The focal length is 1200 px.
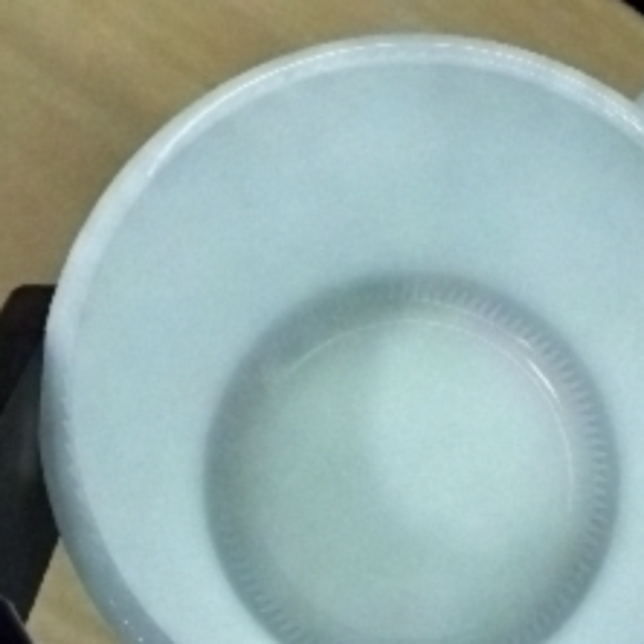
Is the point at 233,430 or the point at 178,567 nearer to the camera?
the point at 178,567

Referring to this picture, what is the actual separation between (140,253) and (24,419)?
0.028 meters

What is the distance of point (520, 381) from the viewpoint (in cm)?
20.8

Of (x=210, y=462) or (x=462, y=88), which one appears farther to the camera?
(x=210, y=462)

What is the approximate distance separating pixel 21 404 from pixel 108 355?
0.021m

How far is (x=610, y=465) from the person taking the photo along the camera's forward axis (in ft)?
0.655

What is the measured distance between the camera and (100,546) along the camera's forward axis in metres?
0.123

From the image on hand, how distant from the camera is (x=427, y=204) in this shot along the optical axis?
17.7 cm

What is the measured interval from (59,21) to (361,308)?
8.1cm

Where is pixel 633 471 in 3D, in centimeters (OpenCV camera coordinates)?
(4.9, 2.3, 18.5)

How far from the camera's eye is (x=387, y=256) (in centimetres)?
20.0

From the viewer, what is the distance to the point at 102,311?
0.446 feet

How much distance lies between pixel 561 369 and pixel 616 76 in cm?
7.9

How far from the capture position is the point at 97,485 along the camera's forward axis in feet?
0.429

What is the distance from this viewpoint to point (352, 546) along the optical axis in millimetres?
203

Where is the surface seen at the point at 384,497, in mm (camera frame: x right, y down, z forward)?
(11, 29, 205)

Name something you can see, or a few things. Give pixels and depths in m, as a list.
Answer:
- white mug (497, 436): 0.206 m
